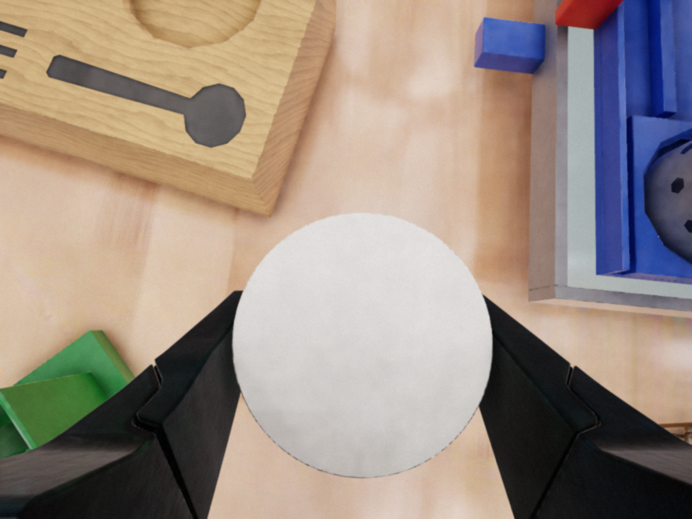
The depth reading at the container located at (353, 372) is 9.0 centimetres.
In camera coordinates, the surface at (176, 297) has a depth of 23.0 centimetres.
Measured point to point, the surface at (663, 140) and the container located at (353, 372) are 18.6 centimetres apart.
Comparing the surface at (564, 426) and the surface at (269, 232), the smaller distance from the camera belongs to the surface at (564, 426).
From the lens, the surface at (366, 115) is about 25.4 centimetres away.
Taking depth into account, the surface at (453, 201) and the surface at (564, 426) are 19.0 centimetres apart.
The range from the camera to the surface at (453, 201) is 24.7 centimetres.
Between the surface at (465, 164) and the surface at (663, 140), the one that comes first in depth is the surface at (663, 140).
